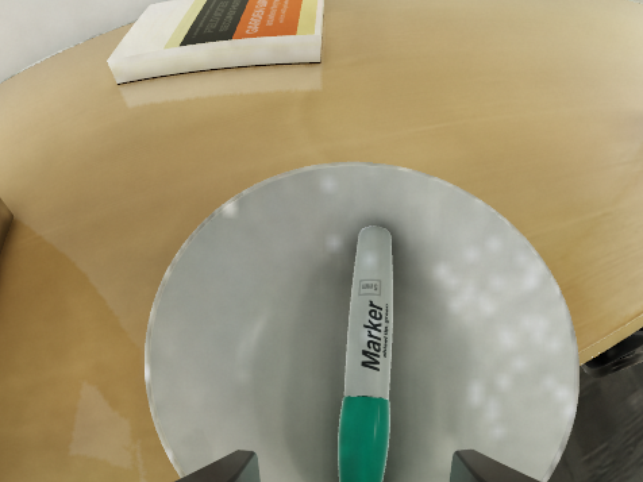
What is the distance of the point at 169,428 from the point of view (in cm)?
12.3

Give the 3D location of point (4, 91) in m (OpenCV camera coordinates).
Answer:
(-0.445, -0.214, 0.384)

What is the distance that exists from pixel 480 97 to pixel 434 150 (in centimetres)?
9.0

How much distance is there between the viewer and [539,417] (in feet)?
0.42

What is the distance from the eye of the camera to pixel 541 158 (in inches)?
10.64

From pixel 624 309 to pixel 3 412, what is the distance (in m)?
0.43

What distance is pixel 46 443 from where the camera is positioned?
0.566ft

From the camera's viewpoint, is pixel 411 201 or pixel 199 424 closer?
pixel 199 424

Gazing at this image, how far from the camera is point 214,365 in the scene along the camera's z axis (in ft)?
0.56

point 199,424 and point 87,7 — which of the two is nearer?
point 199,424

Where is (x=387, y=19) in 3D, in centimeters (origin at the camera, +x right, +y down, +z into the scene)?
(7.0, -25.3, 38.5)

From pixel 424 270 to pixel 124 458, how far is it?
0.20 m

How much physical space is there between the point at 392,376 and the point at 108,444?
16.6cm

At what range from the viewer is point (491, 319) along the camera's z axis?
177 mm

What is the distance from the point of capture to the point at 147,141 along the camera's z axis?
0.29 meters

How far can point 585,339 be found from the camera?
19.4 cm

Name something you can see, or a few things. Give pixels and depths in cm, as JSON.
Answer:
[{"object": "marker", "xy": [376, 284], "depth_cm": 17.5}, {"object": "book", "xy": [249, 14], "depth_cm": 33.8}]
